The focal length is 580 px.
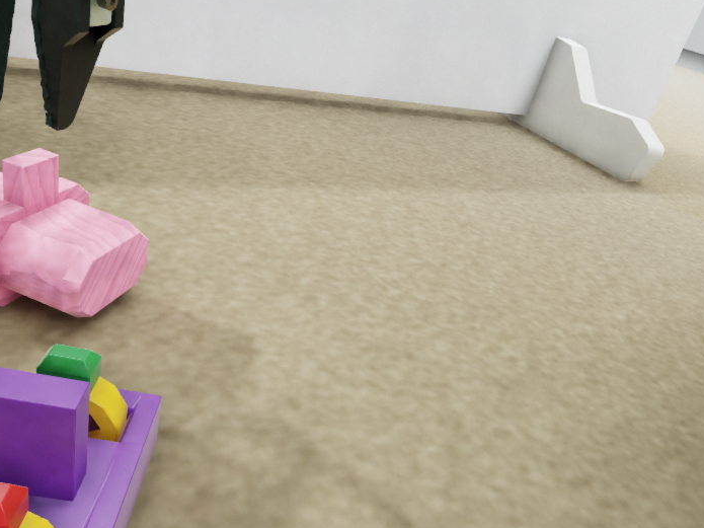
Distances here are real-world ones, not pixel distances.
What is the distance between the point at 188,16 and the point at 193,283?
26.9 centimetres

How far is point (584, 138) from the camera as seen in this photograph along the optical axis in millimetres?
572

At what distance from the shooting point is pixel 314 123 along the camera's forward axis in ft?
1.519

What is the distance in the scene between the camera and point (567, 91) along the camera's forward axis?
586mm

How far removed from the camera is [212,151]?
1.179 ft

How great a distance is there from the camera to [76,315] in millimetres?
191

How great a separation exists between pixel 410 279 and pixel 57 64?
0.176 meters

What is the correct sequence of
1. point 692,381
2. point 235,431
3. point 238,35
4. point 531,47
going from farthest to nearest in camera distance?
1. point 531,47
2. point 238,35
3. point 692,381
4. point 235,431

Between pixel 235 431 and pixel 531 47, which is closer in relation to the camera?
pixel 235 431

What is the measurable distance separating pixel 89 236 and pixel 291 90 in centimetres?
37.5

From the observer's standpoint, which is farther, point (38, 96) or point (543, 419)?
point (38, 96)

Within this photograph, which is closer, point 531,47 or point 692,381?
point 692,381

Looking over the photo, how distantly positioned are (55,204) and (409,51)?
0.396m

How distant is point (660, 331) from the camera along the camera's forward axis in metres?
0.300

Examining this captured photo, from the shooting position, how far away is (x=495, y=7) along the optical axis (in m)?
0.542

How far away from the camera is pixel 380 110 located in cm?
54.7

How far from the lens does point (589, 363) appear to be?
0.257 meters

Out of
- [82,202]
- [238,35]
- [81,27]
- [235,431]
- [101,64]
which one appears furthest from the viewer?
[238,35]

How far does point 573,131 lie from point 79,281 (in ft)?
1.716

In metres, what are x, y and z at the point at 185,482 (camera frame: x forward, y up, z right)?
(0.156, -0.058, -0.044)

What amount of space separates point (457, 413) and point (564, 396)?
5.3 centimetres

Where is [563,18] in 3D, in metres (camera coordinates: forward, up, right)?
(0.587, 0.247, 0.213)

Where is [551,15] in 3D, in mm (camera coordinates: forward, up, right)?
(578, 246, 198)
